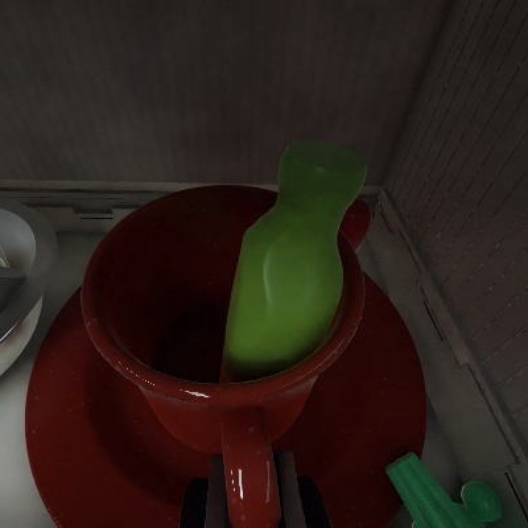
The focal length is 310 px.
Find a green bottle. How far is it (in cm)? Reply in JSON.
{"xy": [316, 198], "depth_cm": 6.7}
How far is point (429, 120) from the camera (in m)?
0.22
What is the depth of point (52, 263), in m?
0.20
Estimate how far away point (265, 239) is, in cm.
7.9
